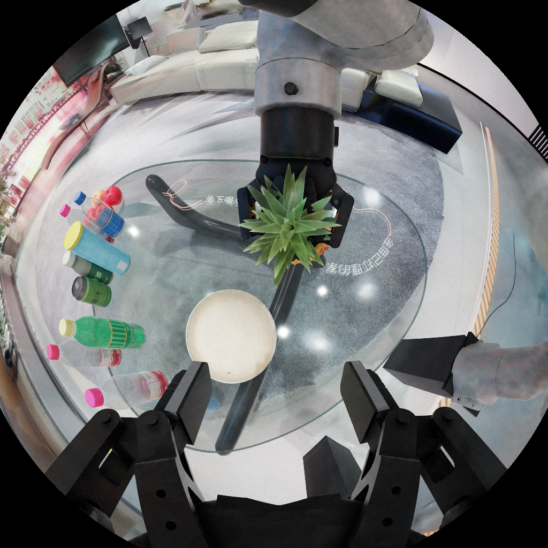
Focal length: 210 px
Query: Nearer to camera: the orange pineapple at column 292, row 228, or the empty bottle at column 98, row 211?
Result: orange pineapple
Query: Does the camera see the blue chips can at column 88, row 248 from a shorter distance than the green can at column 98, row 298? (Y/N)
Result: Y
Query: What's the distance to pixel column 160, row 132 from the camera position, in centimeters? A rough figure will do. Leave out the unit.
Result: 129
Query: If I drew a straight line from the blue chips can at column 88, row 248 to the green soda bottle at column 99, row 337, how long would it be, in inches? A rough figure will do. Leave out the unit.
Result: 8
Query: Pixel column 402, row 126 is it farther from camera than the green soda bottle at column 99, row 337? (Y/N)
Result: Y
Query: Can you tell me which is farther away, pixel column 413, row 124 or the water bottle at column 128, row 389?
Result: pixel column 413, row 124
